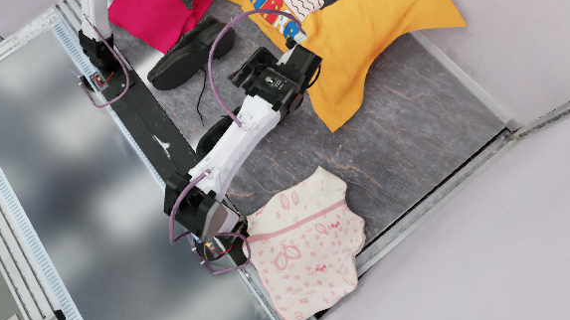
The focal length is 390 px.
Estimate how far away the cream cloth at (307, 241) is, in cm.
90.4
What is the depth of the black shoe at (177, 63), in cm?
115.9
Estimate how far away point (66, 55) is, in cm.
122.5
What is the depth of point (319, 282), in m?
0.939
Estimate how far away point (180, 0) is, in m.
1.207
